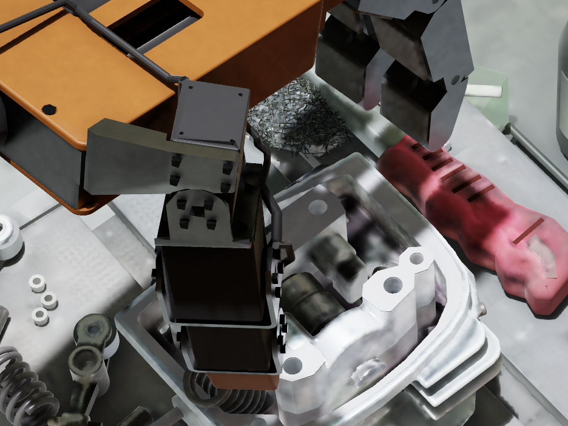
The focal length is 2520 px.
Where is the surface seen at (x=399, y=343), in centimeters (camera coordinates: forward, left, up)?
(107.4, -4.9, -5.6)

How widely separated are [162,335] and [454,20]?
19.6 centimetres

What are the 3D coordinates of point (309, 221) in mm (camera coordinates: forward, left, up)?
(1074, -11, -3)

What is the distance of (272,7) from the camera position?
0.91 meters

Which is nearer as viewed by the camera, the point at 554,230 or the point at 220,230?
the point at 220,230

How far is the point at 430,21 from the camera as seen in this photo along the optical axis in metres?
1.01

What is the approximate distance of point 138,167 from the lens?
0.85 m

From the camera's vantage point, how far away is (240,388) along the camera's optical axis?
987 millimetres

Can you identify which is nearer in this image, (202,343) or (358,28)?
(202,343)

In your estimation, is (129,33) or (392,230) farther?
(392,230)

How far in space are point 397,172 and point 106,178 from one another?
0.34 m

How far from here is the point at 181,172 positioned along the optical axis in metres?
0.85

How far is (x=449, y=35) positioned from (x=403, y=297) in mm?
111

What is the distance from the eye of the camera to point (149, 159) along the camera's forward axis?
84.7 cm

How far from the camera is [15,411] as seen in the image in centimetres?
114.1

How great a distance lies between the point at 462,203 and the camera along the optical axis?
1.17 metres

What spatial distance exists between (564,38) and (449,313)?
47.7 cm
